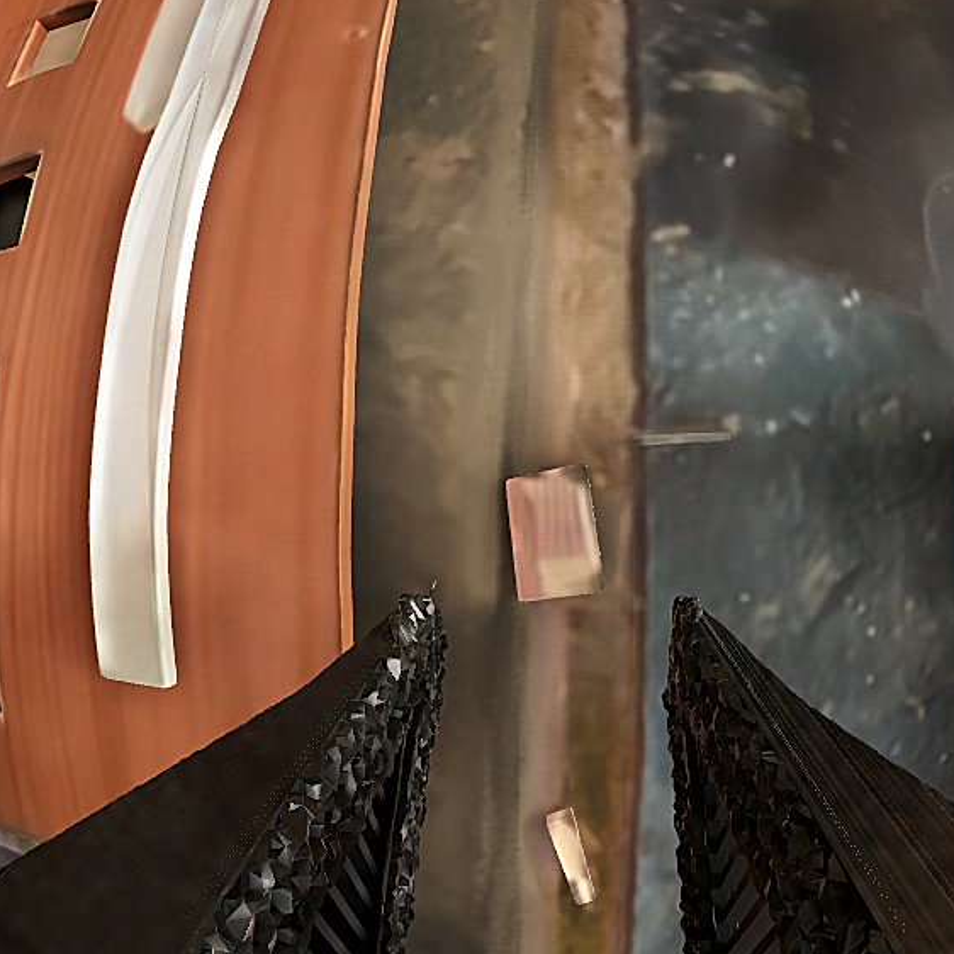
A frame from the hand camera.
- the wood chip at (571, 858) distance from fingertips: 98 millimetres
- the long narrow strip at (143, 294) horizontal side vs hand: left
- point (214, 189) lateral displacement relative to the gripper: 92 millimetres to the left
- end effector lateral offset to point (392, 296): 46 millimetres to the left
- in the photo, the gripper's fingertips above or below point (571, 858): above
